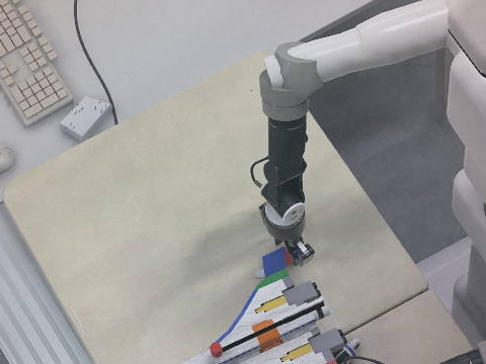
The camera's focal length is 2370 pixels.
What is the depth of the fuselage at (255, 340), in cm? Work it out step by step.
Actual span: about 5.0 cm
Edge pixels: (250, 328), (261, 352)
Span in pixels = sqrt((261 - 250)^2 + (352 - 328)^2) = 26 px
Distance = focal length * actual span / span in pixels = 2370 * 5.0 / 26 = 455.8 cm
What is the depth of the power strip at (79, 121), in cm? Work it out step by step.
Actual span: about 9.0 cm
Edge pixels: (70, 133), (98, 100)
Span in pixels = sqrt((98 - 70)^2 + (133 - 100)^2) = 43 px
Distance = focal length * actual span / span in pixels = 2370 * 9.0 / 43 = 496.0 cm
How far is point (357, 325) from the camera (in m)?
4.433
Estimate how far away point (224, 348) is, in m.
4.287
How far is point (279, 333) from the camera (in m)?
4.291
